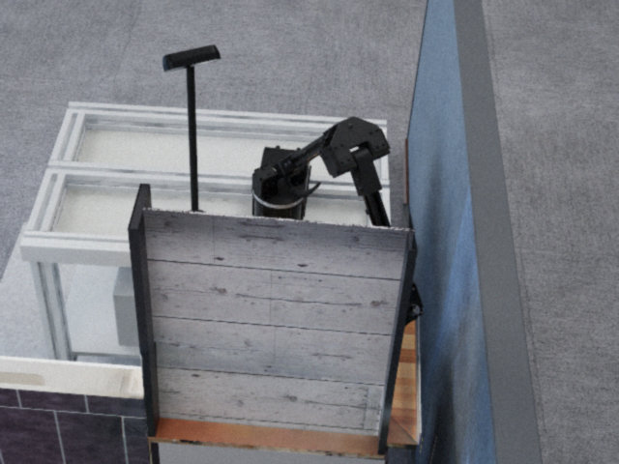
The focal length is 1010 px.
depth at the surface at <592, 387>	2.3 m
3D distance between the surface at <206, 427> and the surface at <608, 304>	1.4 m
more remote of the surface at <443, 302> and the surface at <206, 427>	the surface at <443, 302>
the surface at <207, 50>-the surface at <608, 304> closer to camera	the surface at <207, 50>
the surface at <209, 146> depth (from camera)	2.1 m
